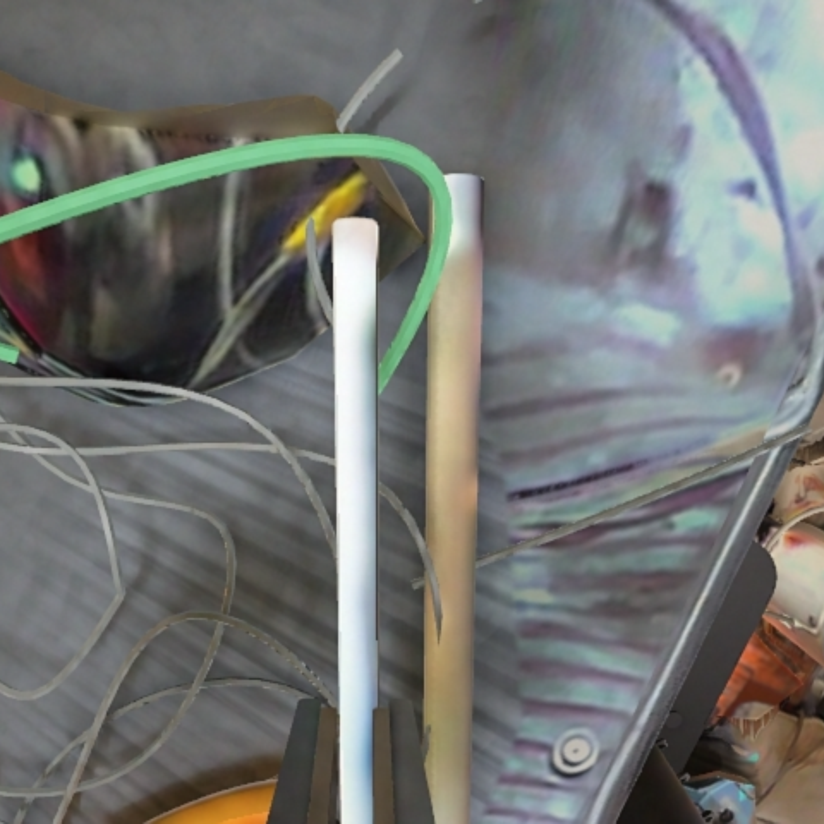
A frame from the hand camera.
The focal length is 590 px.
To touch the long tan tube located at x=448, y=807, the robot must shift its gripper 1.1 in right, 2.6 in down and 2.1 in forward.
